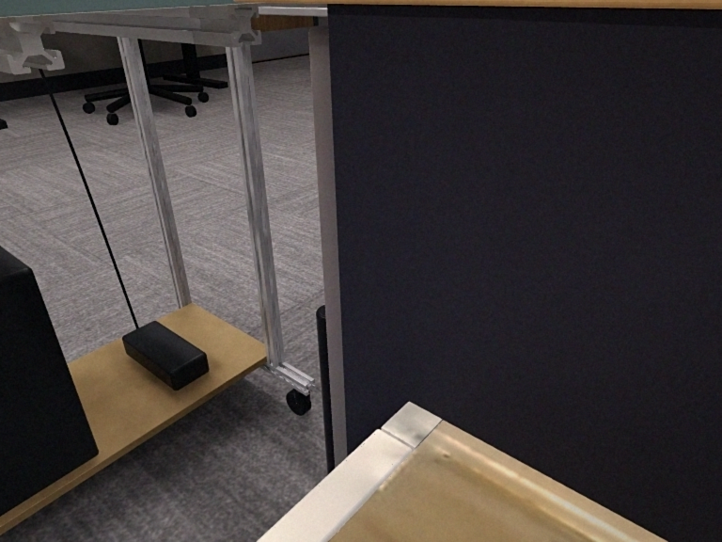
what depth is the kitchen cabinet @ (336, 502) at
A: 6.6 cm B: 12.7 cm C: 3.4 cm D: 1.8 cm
B
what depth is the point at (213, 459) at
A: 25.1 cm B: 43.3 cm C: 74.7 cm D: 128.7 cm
C
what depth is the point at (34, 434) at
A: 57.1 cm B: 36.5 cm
A
